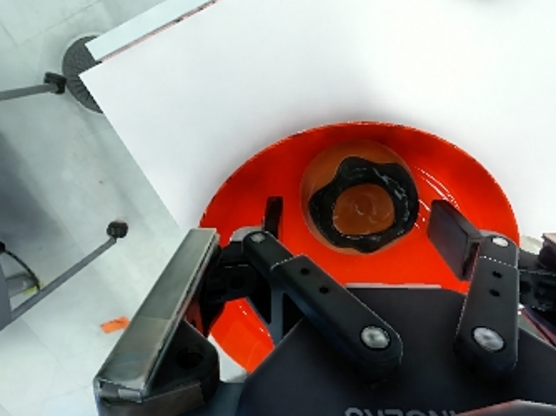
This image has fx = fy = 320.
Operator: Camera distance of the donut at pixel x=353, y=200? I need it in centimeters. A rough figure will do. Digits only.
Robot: 15
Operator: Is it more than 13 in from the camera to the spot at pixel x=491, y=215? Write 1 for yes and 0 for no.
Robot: 0
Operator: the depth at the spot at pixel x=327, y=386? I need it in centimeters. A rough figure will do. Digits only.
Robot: 7
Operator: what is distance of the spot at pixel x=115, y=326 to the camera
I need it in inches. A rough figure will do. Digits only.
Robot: 55
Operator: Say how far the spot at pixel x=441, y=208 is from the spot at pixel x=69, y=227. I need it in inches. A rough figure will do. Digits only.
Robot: 52
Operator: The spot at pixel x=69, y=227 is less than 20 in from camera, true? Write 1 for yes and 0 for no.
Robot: 0
